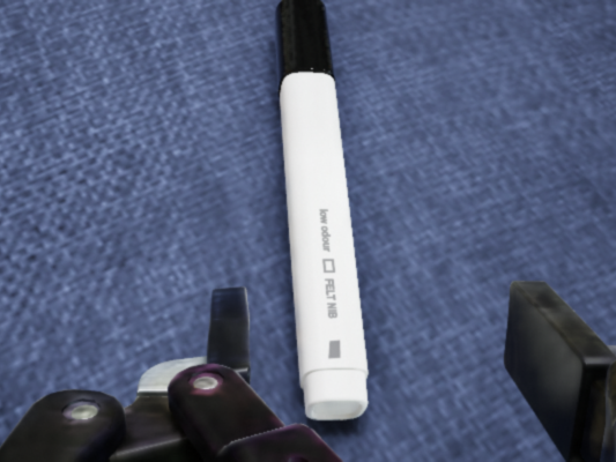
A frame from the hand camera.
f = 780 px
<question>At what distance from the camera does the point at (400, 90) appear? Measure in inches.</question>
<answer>10.5</answer>
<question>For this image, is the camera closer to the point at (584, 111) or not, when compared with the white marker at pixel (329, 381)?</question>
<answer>no</answer>
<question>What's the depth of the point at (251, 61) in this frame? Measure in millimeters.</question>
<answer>267</answer>
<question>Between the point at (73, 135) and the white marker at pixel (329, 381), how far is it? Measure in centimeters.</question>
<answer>11.6</answer>
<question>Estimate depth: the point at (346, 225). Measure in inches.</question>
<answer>8.5</answer>
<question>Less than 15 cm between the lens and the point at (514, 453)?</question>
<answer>no</answer>
